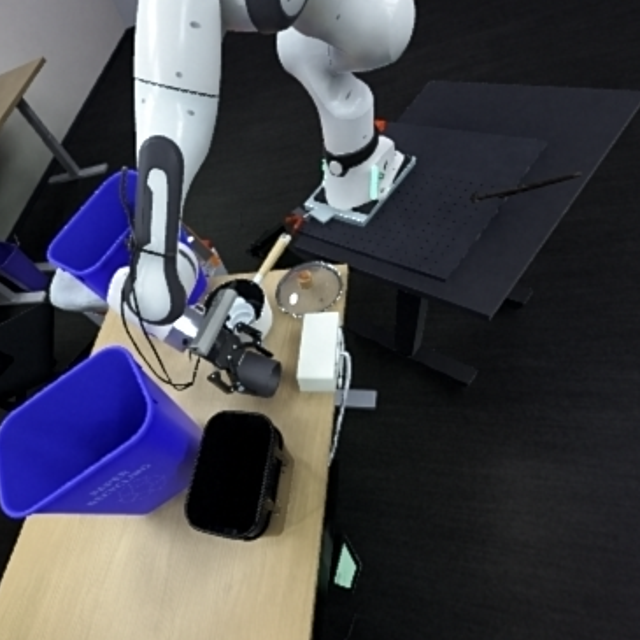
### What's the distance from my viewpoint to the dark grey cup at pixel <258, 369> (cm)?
Depth: 73 centimetres.

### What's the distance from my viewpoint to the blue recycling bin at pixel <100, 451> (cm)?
Depth: 66 centimetres.

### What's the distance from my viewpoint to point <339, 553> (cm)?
Depth: 113 centimetres.

